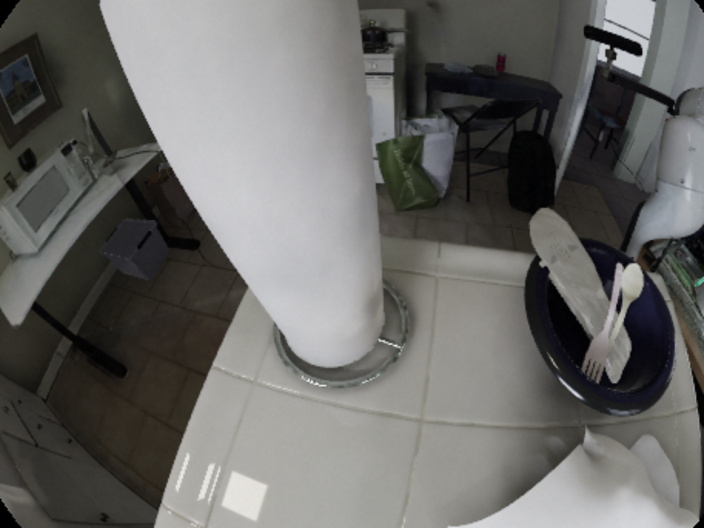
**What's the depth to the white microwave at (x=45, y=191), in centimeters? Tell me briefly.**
About 82.1 centimetres from the camera.

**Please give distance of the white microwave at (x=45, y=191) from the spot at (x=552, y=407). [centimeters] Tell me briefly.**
Just about 180.7 centimetres.

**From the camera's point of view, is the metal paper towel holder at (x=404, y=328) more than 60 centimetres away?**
no

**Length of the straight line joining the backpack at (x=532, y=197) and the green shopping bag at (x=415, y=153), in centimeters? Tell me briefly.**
Around 83.2 centimetres.

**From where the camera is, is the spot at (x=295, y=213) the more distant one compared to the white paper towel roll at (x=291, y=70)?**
yes

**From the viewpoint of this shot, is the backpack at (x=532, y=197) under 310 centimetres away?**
yes

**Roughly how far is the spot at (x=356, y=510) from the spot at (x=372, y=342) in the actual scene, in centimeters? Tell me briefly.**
approx 14.4 centimetres

